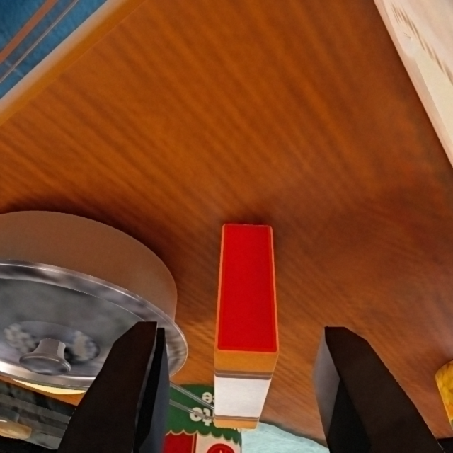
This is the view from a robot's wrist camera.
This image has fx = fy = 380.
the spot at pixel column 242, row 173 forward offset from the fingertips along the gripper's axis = 3 centimeters.
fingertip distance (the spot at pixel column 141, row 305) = 4 centimeters.
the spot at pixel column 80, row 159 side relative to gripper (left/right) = Left.
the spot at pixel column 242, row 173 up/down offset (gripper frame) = 5 centimeters up.
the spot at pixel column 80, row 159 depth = 12 centimeters.
